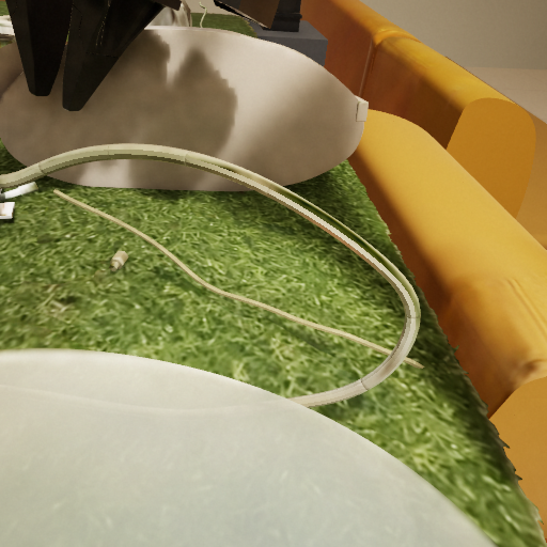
| camera depth of the spot at pixel (473, 133) | 773 mm |
| extra depth of the thin beige wire at pixel (318, 327) over the power cord at pixel (411, 334) | 43 mm |
| the spot at pixel (97, 170) range from camera | 290 mm |
| range offset the spot at pixel (535, 153) behind the spot at pixel (375, 31) | 248 mm |
| more remote of the spot at pixel (266, 16) and the spot at pixel (530, 224) | the spot at pixel (530, 224) |
| measured depth of the spot at pixel (337, 3) | 1416 mm |
| the thin beige wire at pixel (318, 327) to the power cord at pixel (411, 334) straight line | 52 mm |
